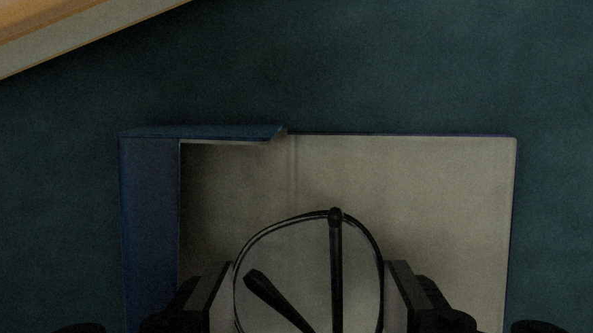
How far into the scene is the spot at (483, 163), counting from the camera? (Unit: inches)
About 6.8 in
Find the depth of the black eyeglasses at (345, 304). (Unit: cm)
About 15.3 cm
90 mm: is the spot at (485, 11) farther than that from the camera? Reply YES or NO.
YES
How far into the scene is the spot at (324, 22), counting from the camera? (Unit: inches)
About 6.7 in
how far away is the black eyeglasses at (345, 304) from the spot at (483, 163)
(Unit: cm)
About 7.4 cm
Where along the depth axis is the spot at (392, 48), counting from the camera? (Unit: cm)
About 17.1 cm
